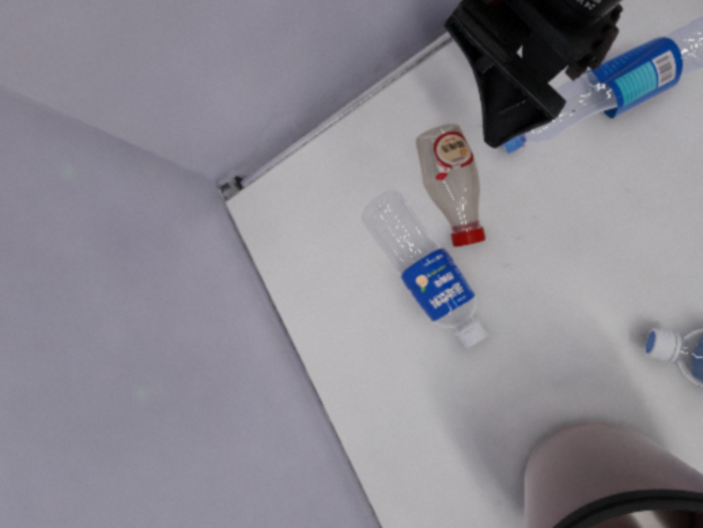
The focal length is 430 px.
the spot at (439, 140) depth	514 mm
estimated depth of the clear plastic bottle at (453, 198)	519 mm
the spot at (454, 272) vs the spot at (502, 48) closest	the spot at (502, 48)
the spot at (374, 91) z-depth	627 mm
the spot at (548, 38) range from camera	293 mm
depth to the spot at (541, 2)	288 mm
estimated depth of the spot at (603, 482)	318 mm
